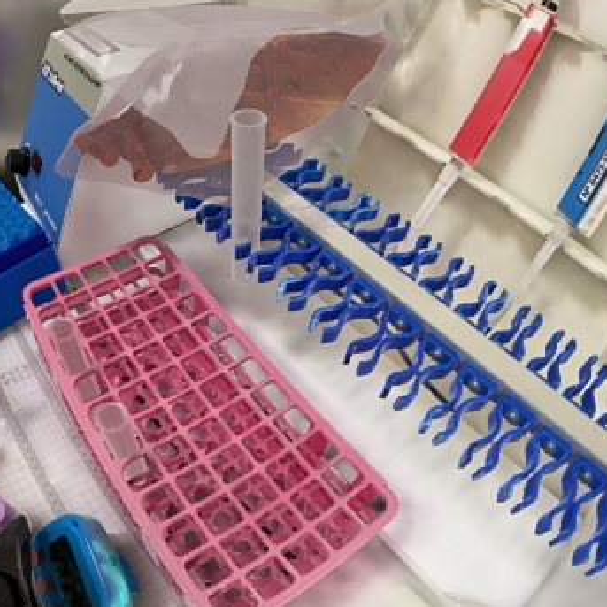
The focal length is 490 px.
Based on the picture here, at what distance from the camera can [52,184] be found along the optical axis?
0.339 m

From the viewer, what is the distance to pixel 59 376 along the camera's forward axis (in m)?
0.252

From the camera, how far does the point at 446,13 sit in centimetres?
31.8

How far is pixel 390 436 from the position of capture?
0.316 meters

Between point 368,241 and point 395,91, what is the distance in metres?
0.166

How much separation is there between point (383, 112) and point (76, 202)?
25.5 centimetres

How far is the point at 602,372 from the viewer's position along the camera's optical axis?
0.222 metres

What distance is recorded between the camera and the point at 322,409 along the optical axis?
1.063ft

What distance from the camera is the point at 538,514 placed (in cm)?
28.3

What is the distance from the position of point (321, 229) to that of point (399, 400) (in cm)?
10.5

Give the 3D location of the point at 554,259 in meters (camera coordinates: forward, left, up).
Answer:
(0.303, -0.171, 0.018)

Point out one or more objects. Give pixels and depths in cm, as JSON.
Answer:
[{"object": "blue timer", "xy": [107, 579], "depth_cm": 20.3}, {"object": "translucent bag", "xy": [197, 2], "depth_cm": 21.6}, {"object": "pink tube rack", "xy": [169, 553], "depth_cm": 20.5}, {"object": "clear tube", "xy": [246, 137], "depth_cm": 20.1}]

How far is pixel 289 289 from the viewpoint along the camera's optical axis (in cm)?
24.3

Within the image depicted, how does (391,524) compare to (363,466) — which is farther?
(391,524)

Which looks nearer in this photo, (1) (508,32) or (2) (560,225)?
(2) (560,225)

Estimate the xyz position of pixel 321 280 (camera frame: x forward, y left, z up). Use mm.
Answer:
(242, -9, 11)

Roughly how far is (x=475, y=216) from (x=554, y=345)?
0.140 metres

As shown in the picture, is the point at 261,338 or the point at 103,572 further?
the point at 261,338
